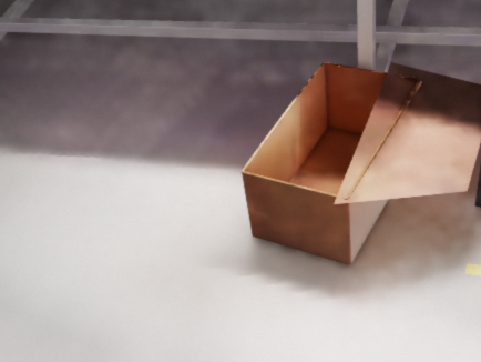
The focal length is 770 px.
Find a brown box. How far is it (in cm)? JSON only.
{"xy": [343, 161], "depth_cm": 212.9}
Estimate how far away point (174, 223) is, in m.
2.103
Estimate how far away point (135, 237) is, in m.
2.097
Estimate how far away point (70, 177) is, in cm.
233.1
